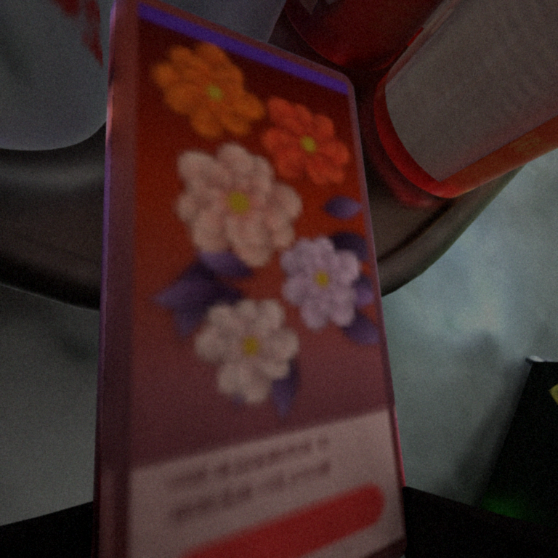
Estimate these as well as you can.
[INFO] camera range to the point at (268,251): 7 cm
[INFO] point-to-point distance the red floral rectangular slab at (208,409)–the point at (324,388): 3 cm
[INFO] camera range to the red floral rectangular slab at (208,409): 6 cm
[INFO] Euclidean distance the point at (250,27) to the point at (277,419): 21 cm
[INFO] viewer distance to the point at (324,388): 7 cm
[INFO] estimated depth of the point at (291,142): 8 cm
